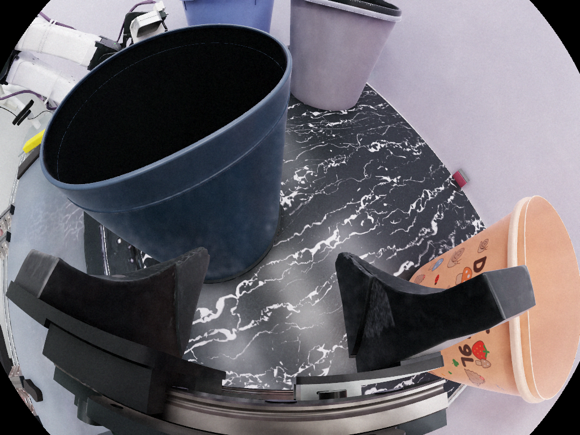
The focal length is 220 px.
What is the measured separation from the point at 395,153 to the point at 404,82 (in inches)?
9.45

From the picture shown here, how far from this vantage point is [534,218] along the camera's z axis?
0.173 meters

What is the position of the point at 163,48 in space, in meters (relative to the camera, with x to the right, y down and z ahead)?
(-0.149, -0.200, 0.180)

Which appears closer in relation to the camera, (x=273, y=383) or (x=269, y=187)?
(x=269, y=187)

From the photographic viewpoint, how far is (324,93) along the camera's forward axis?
0.450 metres

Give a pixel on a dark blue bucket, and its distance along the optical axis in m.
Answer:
[204,111], 0.292 m

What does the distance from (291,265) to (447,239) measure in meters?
0.331

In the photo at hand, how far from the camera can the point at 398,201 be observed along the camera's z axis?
1.344 ft

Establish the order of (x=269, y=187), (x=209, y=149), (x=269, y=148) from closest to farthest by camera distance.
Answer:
1. (x=209, y=149)
2. (x=269, y=148)
3. (x=269, y=187)

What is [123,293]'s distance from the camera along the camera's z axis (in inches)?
2.36

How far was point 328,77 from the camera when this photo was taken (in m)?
0.408

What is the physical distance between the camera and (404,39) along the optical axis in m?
0.401

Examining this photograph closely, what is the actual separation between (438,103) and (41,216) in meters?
1.059

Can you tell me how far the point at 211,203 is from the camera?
13.5 cm

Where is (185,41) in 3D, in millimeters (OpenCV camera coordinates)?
(-122, -206, 183)

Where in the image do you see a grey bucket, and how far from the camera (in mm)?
(340, 72), 389 mm

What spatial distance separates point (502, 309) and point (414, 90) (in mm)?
644

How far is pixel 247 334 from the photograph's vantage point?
291 millimetres

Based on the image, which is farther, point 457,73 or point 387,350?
point 457,73
